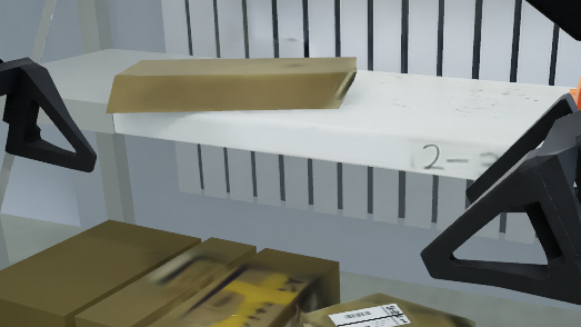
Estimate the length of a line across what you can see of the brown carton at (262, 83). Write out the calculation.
Physical size: about 37.8 cm
Endpoints: (112, 86), (353, 82)
Size in pixels = sqrt((353 - 112)^2 + (86 - 82)^2) = 241 px
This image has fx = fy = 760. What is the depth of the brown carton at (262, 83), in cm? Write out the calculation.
Depth = focal length * physical size / size in pixels = 760 * 37.8 / 241 = 119.2 cm
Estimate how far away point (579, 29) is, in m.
0.327
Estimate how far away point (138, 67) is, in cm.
127.6
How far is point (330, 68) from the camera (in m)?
1.237
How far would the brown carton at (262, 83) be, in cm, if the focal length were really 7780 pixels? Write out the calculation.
Depth = focal length * physical size / size in pixels = 7780 * 37.8 / 241 = 1220.3 cm
